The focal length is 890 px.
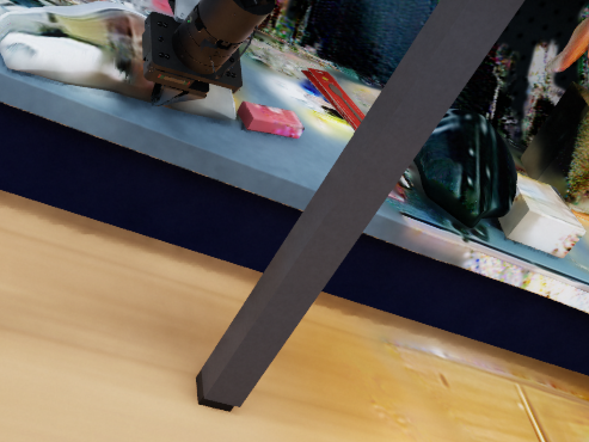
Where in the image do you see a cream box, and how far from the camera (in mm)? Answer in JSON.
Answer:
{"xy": [546, 214], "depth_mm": 1193}

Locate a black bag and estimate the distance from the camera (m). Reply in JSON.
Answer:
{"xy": [473, 159], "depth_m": 1.157}

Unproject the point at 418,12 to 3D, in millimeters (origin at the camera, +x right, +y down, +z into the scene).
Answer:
(194, -325, 1387)

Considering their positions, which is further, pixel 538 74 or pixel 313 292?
pixel 538 74

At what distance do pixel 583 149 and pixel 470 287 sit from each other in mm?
314

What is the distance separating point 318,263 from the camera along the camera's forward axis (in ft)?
2.756

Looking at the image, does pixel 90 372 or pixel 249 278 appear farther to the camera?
pixel 249 278

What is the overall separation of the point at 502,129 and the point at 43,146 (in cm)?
83.7

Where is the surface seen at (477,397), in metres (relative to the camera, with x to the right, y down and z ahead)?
(0.249, 0.240, 1.214)

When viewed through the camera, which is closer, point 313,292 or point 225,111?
point 313,292

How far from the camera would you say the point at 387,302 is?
1255 mm

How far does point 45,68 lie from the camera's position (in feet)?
3.007

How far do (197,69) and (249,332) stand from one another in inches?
10.43

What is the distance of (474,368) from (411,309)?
122mm

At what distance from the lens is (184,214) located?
1109 mm

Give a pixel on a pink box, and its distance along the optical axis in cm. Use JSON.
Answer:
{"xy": [268, 118], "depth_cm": 107.2}

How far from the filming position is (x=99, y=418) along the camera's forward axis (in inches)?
33.85

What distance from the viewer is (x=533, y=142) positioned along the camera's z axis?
147.5 cm

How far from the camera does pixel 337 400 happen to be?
3.474 feet

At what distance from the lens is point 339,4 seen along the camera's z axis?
4.458 feet
